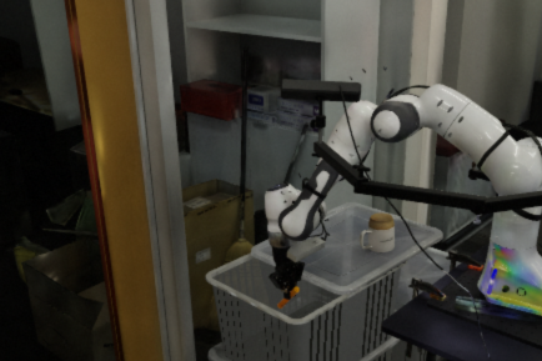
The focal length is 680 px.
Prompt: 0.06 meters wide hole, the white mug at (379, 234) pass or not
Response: no

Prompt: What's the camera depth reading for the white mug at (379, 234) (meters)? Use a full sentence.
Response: The distance from the camera to the white mug at (379, 234) is 2.31 meters.

